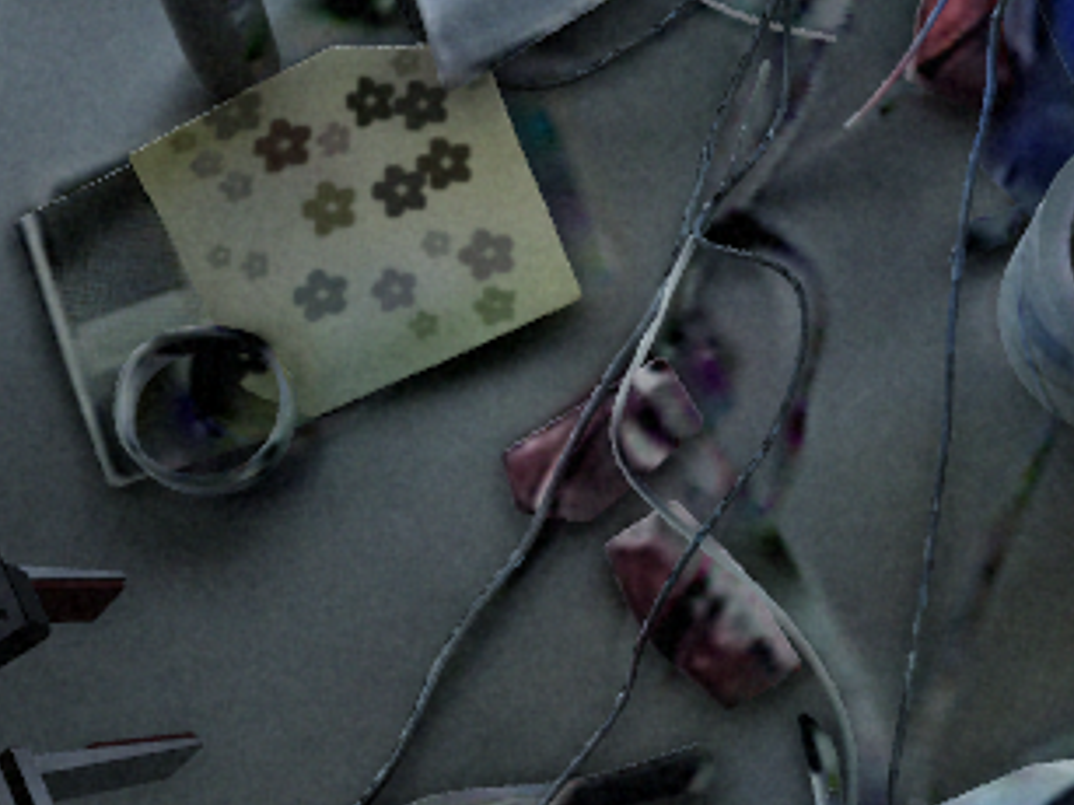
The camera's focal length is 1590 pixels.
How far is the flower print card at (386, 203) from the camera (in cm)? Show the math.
Actual span: about 13.7 cm
Edge pixels: (196, 291), (520, 143)
Span in the image = sqrt((520 - 196)^2 + (291 - 143)^2) = 356 px
Distance = focal length * actual span / span in the image = 1590 * 13.7 / 356 = 61.2 cm
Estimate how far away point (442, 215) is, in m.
0.61
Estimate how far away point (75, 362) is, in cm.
61.0
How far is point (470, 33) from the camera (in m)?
0.62
